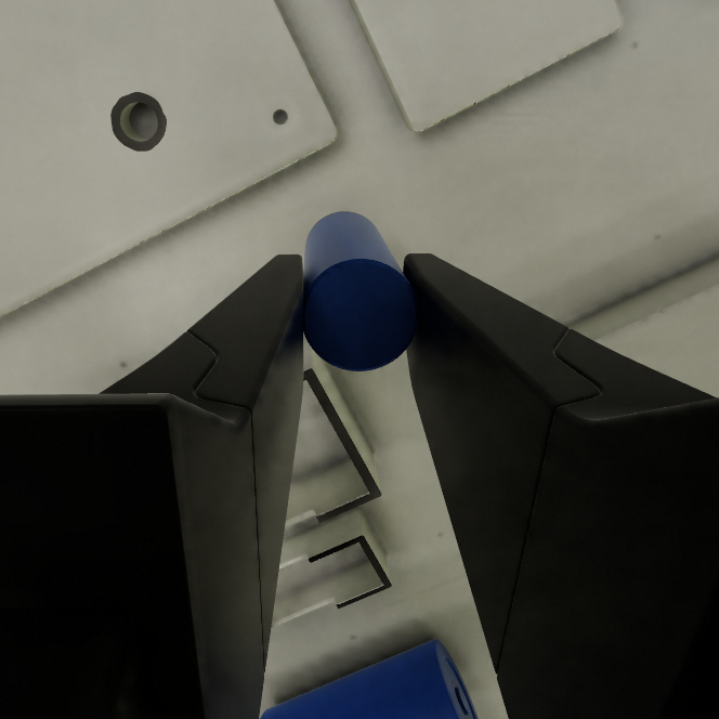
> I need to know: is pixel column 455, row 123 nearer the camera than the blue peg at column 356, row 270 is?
No.
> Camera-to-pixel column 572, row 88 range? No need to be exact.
Around 0.16 m.
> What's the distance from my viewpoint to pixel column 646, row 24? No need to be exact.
Around 0.16 m.
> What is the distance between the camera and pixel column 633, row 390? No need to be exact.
Around 0.06 m.
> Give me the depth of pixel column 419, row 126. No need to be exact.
Around 0.15 m.
